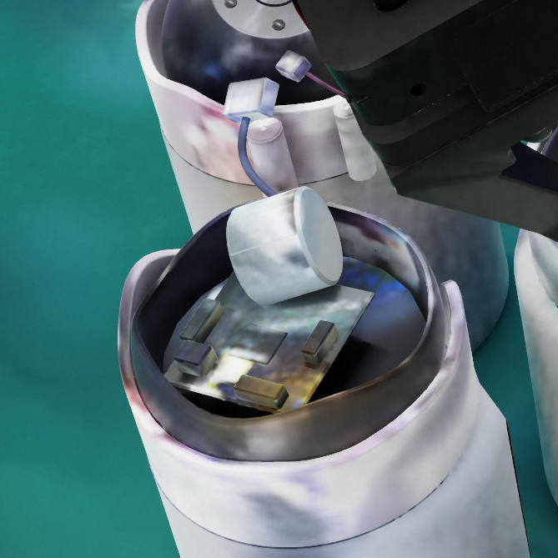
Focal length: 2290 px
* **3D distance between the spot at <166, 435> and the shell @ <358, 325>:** 55mm
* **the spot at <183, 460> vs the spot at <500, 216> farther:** the spot at <183, 460>
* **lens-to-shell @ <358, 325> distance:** 557mm
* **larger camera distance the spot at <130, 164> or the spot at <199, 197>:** the spot at <130, 164>
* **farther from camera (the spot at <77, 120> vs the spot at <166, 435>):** the spot at <77, 120>
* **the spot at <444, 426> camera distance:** 539mm
